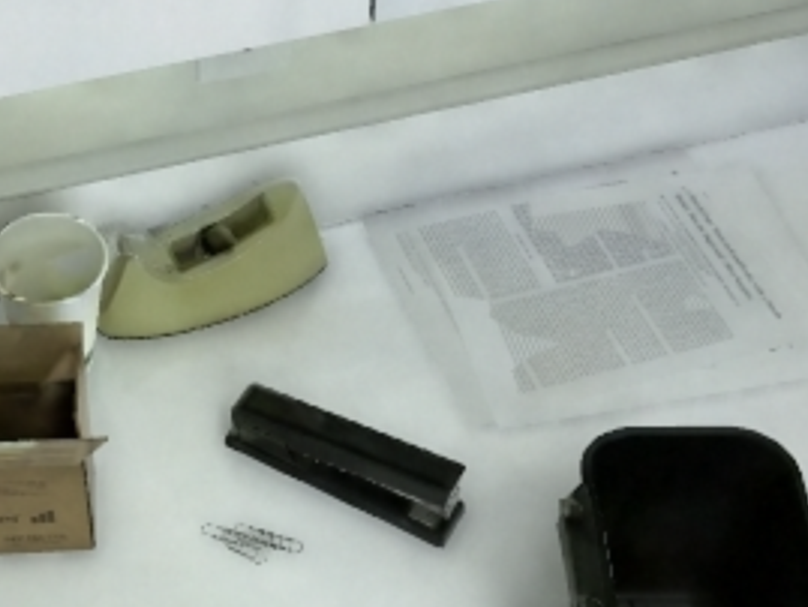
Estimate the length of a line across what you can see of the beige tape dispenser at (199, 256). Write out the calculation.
True span ≈ 8.0 cm
Edge pixels: (187, 219), (222, 321)
Span in pixels = √((222 - 187)² + (321 - 219)²) = 108 px
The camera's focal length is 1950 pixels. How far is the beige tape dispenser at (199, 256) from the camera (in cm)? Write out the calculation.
Distance = focal length · true span / span in pixels = 1950 · 8.0 / 108 = 144.4 cm
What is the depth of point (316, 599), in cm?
127.1
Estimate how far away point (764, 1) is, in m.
1.55
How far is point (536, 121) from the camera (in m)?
1.52
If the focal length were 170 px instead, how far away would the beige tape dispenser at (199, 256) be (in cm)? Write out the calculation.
Distance = focal length · true span / span in pixels = 170 · 8.0 / 108 = 12.6 cm
